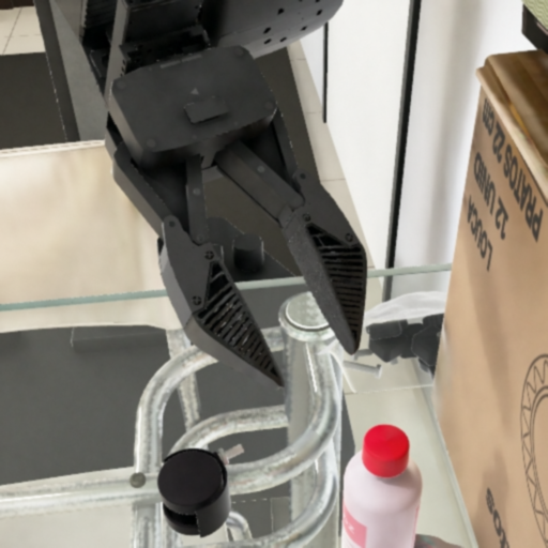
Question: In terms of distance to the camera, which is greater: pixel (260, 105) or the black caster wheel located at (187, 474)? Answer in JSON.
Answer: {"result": "black caster wheel located at (187, 474)"}

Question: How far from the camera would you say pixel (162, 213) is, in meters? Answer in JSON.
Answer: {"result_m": 0.388}

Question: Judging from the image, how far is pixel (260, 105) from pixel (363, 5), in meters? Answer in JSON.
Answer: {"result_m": 1.372}

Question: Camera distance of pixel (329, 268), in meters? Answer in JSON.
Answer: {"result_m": 0.396}

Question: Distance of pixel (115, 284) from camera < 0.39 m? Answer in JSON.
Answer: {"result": false}

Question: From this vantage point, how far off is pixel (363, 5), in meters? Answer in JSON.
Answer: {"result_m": 1.672}

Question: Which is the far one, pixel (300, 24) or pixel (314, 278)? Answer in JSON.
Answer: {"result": "pixel (300, 24)"}

